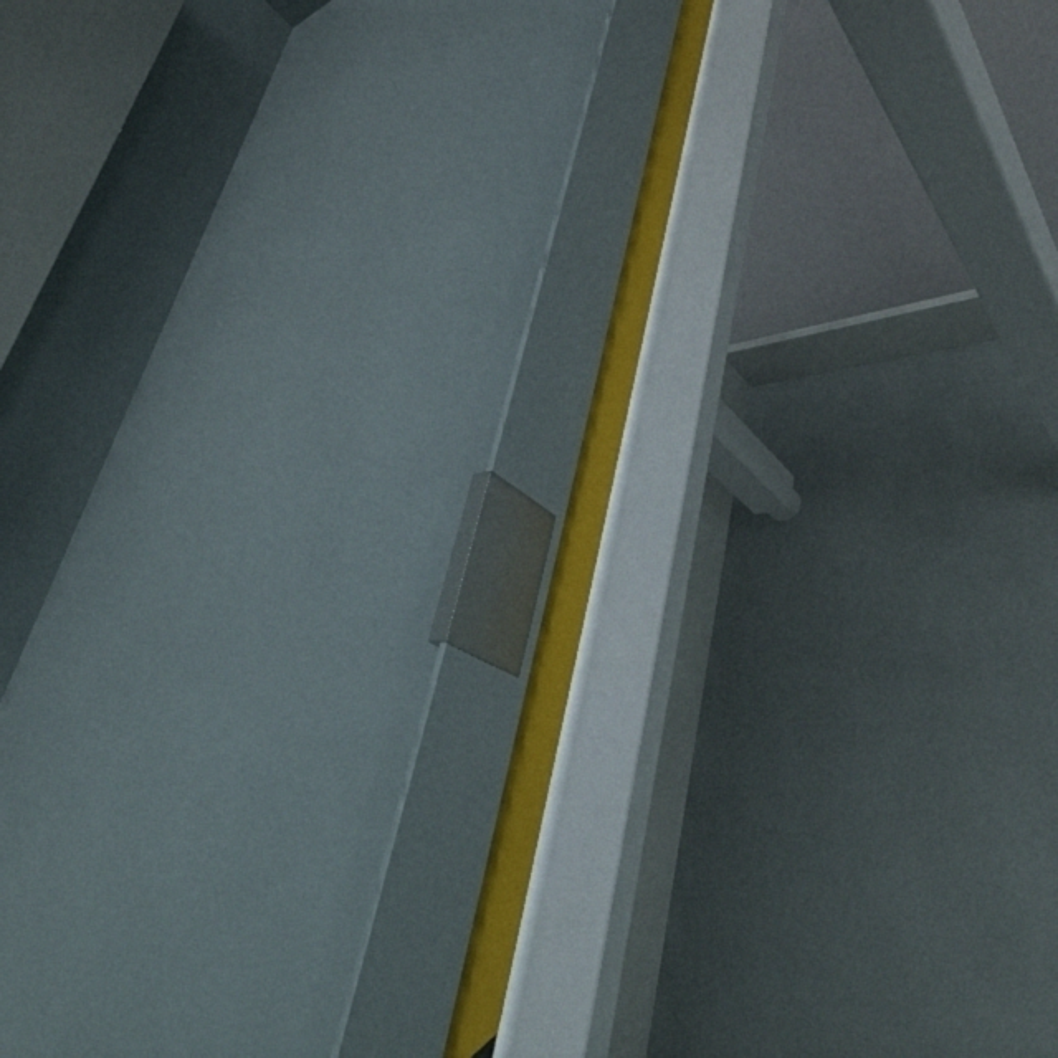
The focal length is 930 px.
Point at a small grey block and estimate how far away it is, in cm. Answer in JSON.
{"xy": [486, 620], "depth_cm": 16.0}
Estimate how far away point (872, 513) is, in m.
1.01
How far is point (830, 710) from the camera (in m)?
0.95
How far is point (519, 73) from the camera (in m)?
0.27
